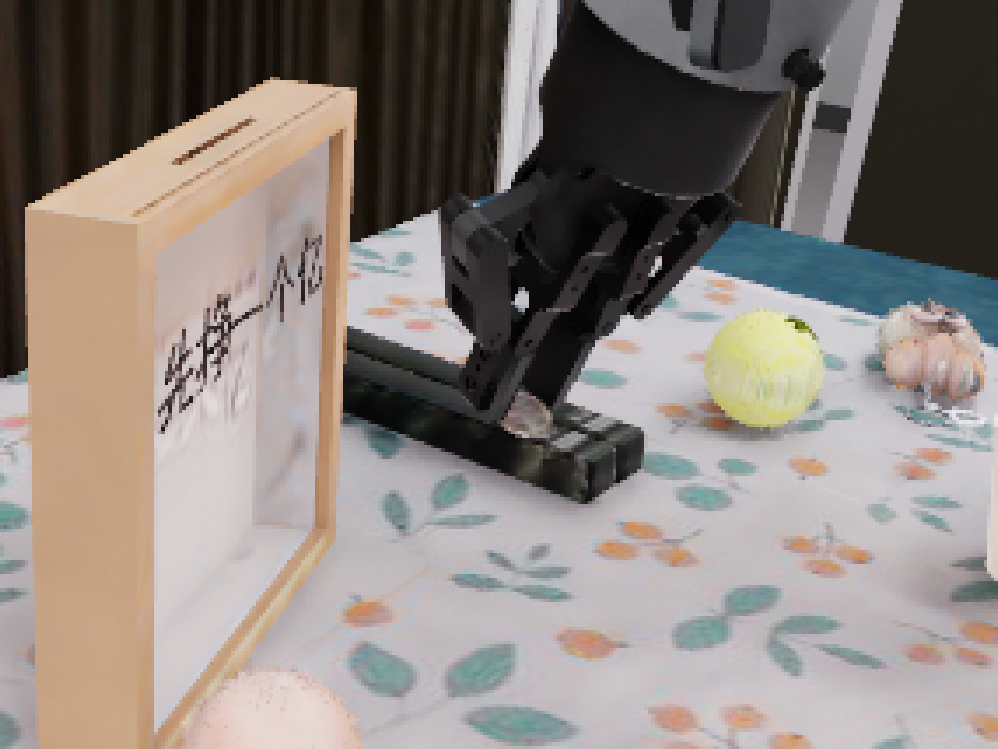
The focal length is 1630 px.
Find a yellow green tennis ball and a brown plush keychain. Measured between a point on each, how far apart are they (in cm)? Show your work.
Yellow green tennis ball: pixel (747, 369), depth: about 93.3 cm
Brown plush keychain: pixel (915, 348), depth: about 101.7 cm
Offset across the image: about 11.6 cm
Depth offset = 101.7 - 93.3 = 8.4 cm
Straight-line distance = sqrt(offset across the image^2 + depth offset^2) = sqrt(11.6^2 + 8.4^2) = 14.3 cm
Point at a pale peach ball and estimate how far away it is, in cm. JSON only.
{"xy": [278, 736], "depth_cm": 55.2}
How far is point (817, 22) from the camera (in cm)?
50.2
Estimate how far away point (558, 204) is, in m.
0.546
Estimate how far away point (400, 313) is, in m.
1.094
